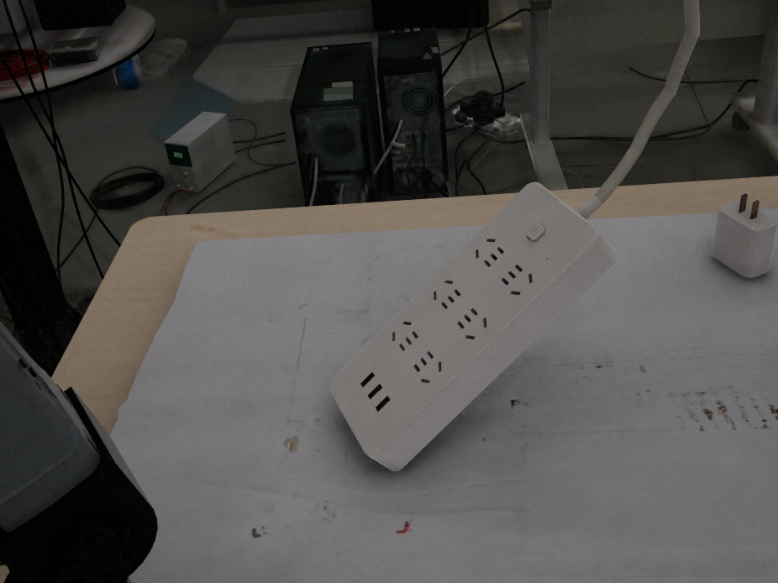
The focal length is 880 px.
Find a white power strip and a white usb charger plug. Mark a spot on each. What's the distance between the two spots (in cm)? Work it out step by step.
White power strip: at (466, 321), depth ≈ 59.0 cm
White usb charger plug: at (752, 249), depth ≈ 72.0 cm
Difference in the image plane ≈ 25.4 cm
Depth difference = 72.0 - 59.0 = 13.0 cm
Total distance = √(difference in the image plane² + depth difference²) = √(25.4² + 13.0²) = 28.5 cm
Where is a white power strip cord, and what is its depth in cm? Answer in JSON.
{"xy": [613, 178], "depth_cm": 59.5}
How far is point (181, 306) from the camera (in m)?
0.790
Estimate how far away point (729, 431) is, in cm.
60.1
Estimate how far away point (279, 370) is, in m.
0.703
